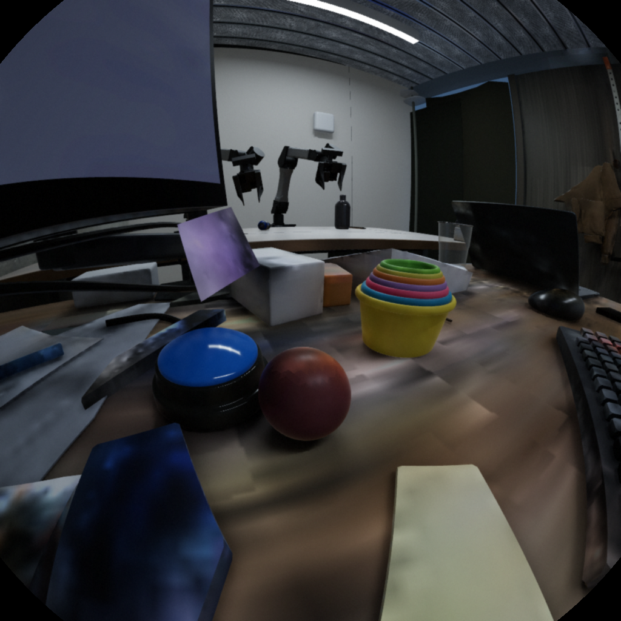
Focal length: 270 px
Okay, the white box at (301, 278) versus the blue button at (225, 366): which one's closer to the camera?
blue button
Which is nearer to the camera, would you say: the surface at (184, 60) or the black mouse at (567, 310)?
surface at (184, 60)
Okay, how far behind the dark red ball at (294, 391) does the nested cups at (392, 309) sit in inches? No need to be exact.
3
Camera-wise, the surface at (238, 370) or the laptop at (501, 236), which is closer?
surface at (238, 370)
